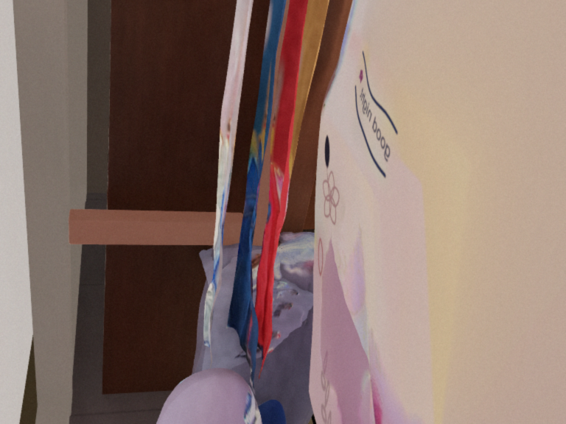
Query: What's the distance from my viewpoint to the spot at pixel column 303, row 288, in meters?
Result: 0.835
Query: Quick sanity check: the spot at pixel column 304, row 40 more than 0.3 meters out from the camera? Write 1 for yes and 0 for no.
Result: 1
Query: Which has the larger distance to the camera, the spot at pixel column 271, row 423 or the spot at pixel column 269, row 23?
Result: spot at pixel column 271, row 423
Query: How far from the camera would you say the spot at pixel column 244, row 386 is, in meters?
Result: 0.686
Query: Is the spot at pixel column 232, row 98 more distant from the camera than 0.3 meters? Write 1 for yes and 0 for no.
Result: 1
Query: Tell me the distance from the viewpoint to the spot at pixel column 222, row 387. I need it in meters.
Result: 0.661
